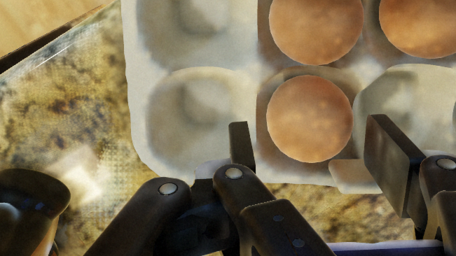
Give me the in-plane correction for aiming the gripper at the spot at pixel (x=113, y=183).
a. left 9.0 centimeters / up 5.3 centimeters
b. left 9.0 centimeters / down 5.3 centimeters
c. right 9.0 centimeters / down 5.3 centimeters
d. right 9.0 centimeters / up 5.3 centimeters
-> b
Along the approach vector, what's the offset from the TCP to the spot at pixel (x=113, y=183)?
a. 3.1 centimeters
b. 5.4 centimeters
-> b
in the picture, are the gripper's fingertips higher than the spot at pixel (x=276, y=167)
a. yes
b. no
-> a
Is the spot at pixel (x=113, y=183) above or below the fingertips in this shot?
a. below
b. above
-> a
